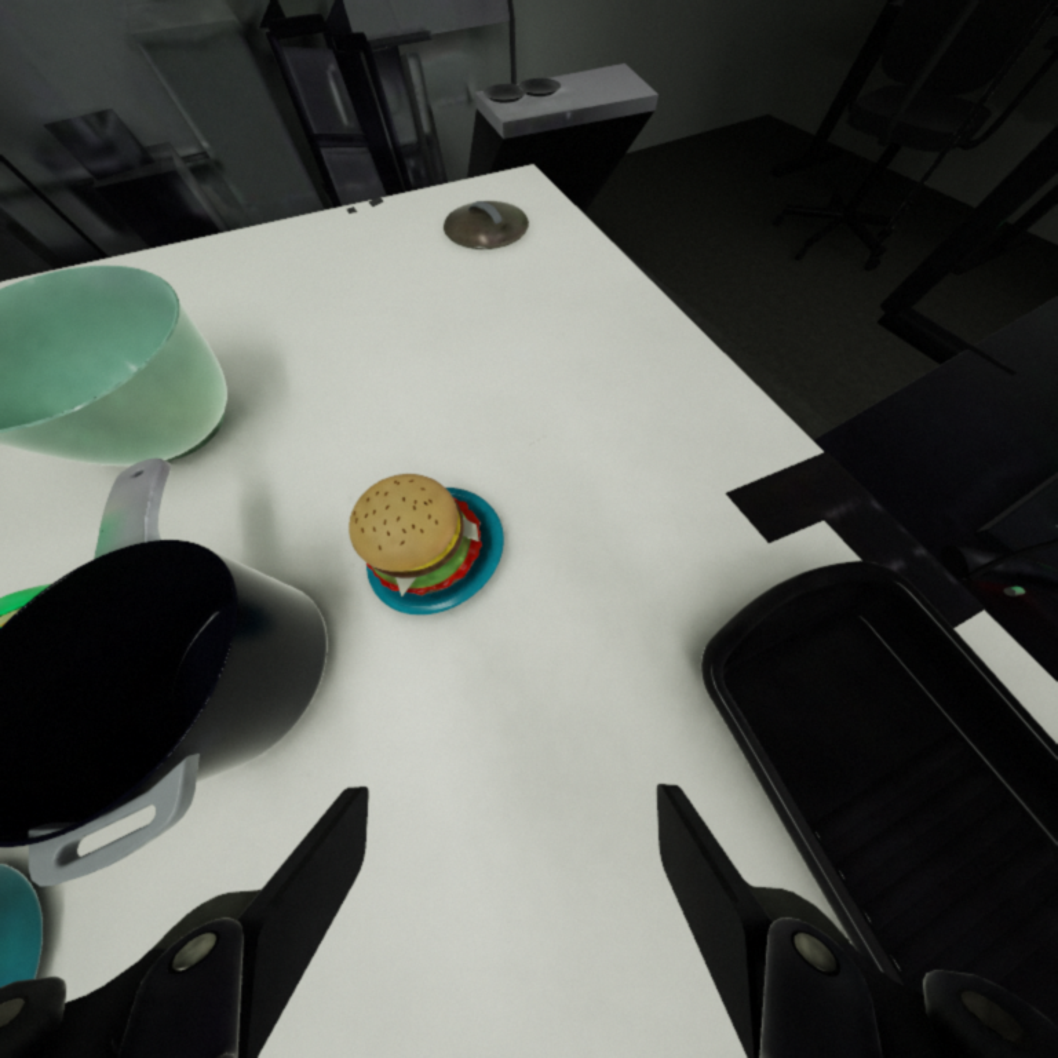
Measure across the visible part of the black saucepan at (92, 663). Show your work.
Real span: about 12.1 cm
Opposite edges: (28, 602), (211, 778)
Span in the image = sqrt((211 - 28)^2 + (778 - 602)^2) = 254 px
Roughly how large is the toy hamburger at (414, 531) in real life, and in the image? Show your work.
Real span: about 7.9 cm
Opposite edges: (376, 483), (454, 582)
Span in the image = sqrt((454 - 376)^2 + (582 - 483)^2) = 126 px
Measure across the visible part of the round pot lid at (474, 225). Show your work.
Real span: about 11.4 cm
Opposite edges: (443, 225), (528, 225)
Span in the image = 528 - 443 = 85 px
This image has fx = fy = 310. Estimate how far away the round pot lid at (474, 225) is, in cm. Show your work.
Distance = focal length * real span / span in the image = 310 * 11.4 / 85 = 41.6 cm
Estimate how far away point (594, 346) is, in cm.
32.8
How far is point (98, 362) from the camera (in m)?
0.27
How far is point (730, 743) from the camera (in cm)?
18.9
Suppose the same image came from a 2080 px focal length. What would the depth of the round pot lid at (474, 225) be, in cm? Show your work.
Distance = focal length * real span / span in the image = 2080 * 11.4 / 85 = 279.0 cm
